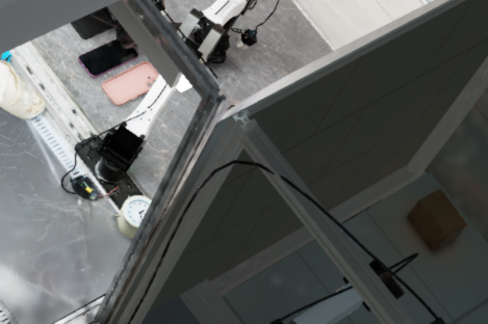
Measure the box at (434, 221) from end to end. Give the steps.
Physical size: about 11.5 cm
Edges: (418, 233), (454, 207)
Apparent size = sqrt((454 - 418)^2 + (233 - 207)^2) = 44 px
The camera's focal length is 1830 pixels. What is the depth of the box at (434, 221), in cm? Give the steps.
Distance from the camera = focal length * physical size / apparent size = 1830 * 11.5 / 44 = 478.3 cm
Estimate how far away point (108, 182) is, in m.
4.36
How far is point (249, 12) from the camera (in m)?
4.79
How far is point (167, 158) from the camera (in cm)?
447.6
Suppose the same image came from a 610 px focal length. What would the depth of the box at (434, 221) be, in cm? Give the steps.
Distance from the camera = focal length * physical size / apparent size = 610 * 11.5 / 44 = 159.4 cm
